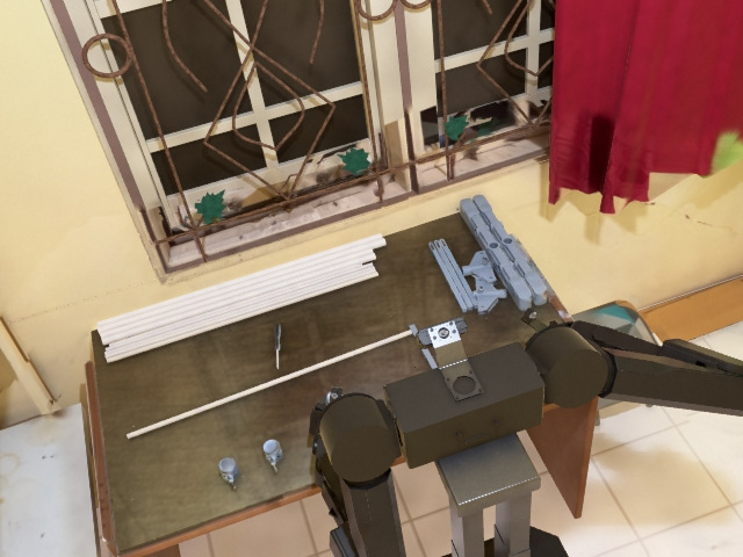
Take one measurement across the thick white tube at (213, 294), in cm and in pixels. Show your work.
Physical size ~ 84.2 cm
Edges: (97, 330), (385, 241)
Size in the image = sqrt((385 - 97)**2 + (330 - 241)**2) = 301 px
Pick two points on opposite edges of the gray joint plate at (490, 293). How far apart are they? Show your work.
Physical size ~ 8.6 cm
Edges: (473, 296), (505, 296)
Size in the image = 505 - 473 = 32 px
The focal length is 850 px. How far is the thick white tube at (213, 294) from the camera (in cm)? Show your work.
Distance from the camera = focal length * physical size / size in the image = 850 * 84.2 / 301 = 237.8 cm
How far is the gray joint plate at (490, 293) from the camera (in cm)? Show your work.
Distance from the camera = focal length * physical size / size in the image = 850 * 8.6 / 32 = 228.4 cm
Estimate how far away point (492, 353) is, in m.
1.529
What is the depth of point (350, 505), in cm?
155.3
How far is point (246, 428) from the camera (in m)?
2.096
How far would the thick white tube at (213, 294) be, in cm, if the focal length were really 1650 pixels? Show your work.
Distance from the camera = focal length * physical size / size in the image = 1650 * 84.2 / 301 = 461.6 cm
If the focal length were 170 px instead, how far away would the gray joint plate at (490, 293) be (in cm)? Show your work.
Distance from the camera = focal length * physical size / size in the image = 170 * 8.6 / 32 = 45.7 cm
